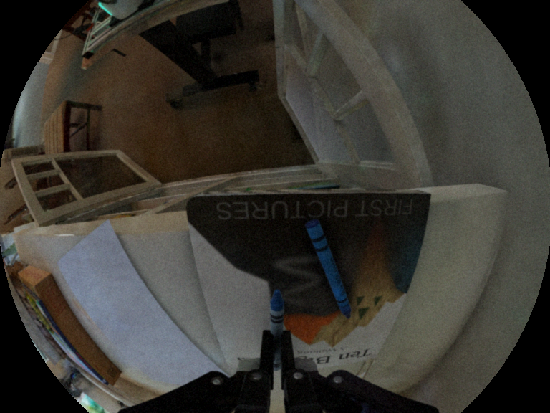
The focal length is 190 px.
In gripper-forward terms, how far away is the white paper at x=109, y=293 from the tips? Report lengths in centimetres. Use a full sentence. The forward distance from the fingertips along the gripper's pointing direction to the white paper at x=109, y=293 is 3.9 centimeters.
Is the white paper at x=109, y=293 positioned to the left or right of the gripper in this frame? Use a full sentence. To line up with the white paper at x=109, y=293, the gripper must shift left.
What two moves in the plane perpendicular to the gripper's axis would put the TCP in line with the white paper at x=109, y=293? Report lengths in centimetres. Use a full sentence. It's 19.6 centimeters left and 1.1 centimeters down in the gripper's frame.
